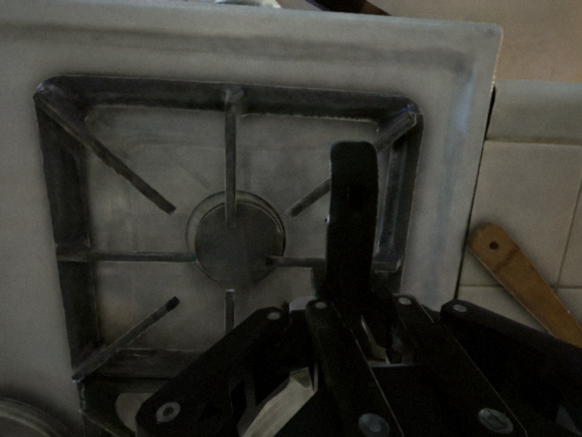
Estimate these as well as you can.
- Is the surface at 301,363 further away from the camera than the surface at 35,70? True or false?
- false
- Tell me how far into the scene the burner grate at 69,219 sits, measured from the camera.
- ~23.4 cm
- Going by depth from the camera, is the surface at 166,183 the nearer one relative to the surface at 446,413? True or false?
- false
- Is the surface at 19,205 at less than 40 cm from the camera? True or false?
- true
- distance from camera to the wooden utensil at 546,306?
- ~25.5 cm
